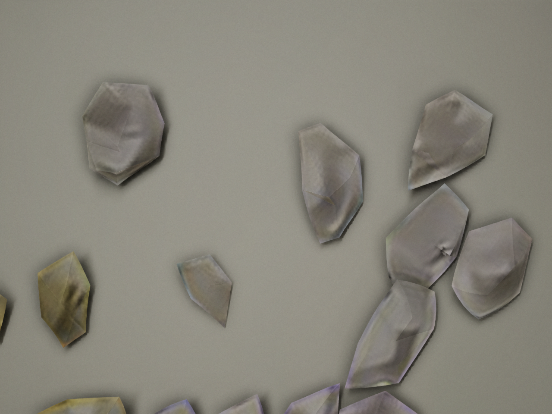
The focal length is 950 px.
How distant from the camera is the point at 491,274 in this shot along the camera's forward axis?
0.936ft

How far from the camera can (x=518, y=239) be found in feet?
0.941

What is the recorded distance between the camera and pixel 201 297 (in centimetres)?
29.3

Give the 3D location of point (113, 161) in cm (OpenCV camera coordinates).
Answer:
(-5.1, -1.4, 29.6)

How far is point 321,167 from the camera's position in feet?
0.954

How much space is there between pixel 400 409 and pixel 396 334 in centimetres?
2.2

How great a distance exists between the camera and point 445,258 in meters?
0.290

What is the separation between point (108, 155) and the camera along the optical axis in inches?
11.69

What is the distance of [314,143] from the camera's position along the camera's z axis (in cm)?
29.2

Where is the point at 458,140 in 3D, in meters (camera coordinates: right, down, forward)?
(0.055, -0.020, 0.289)

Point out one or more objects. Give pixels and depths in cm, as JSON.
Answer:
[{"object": "olive-yellow flake", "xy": [70, 286], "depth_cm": 29.1}, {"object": "grey paper scrap", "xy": [383, 360], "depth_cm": 28.3}]

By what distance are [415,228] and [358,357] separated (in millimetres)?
42

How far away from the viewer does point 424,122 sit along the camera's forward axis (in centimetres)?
29.1
